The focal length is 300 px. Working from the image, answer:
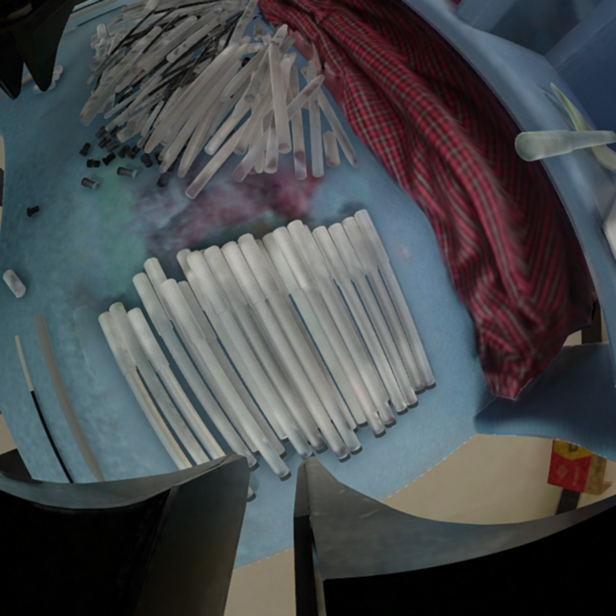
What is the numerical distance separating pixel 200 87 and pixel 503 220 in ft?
0.757

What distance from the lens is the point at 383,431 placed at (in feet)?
0.604

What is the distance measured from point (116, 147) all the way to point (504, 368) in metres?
0.346

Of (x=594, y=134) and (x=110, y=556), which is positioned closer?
(x=110, y=556)

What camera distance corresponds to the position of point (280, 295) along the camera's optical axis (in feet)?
0.600

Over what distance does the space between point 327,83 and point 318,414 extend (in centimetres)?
28.4

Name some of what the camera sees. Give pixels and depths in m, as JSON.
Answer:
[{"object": "finished pen", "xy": [111, 330], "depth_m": 0.163}, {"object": "heaped barrel", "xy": [224, 69], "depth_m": 0.184}, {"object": "stacked pen", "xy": [234, 333], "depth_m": 0.173}]

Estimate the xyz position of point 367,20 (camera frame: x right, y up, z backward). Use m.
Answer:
(0.054, 0.262, -0.183)

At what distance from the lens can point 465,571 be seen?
21 mm

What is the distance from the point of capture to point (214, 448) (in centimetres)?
16.7

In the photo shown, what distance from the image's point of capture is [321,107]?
22.8 centimetres

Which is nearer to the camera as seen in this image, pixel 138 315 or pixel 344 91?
pixel 138 315

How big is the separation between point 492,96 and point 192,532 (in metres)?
0.218

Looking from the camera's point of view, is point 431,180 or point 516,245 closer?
point 516,245

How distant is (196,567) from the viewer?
0.041 metres

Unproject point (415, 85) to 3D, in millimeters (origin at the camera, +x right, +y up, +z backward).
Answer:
(73, 150, -156)

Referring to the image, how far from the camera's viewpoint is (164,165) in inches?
6.90

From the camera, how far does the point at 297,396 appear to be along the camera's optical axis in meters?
0.180
